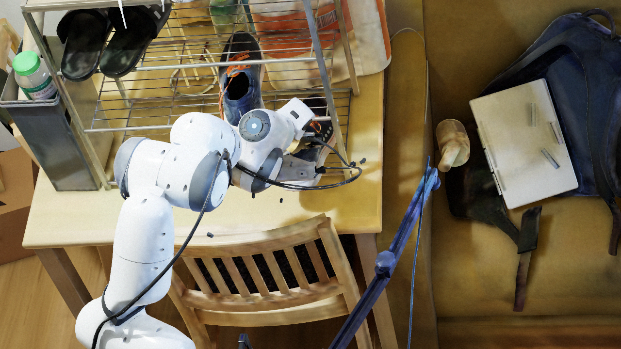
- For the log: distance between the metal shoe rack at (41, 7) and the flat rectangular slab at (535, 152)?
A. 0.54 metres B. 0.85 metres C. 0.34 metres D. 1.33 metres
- D
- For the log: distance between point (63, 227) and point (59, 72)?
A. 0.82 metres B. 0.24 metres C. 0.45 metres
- C
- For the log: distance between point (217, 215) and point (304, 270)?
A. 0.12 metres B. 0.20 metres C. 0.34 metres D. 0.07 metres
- C
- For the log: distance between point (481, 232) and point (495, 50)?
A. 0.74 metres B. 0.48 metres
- B
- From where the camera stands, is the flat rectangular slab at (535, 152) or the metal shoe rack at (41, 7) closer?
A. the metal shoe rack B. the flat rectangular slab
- A
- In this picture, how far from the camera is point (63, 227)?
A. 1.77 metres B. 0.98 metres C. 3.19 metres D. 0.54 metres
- C
